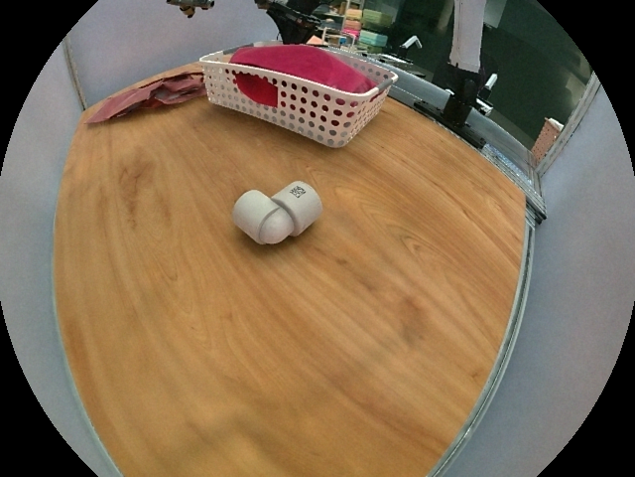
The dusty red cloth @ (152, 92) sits 33 centimeters from the camera.
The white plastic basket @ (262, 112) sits 28 centimeters from the camera.
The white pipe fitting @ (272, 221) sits 16 centimeters from the camera.
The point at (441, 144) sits 35 centimeters from the camera.
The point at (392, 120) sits 37 centimeters from the camera.
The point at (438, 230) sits 22 centimeters from the camera.
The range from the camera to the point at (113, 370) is 10 centimeters.
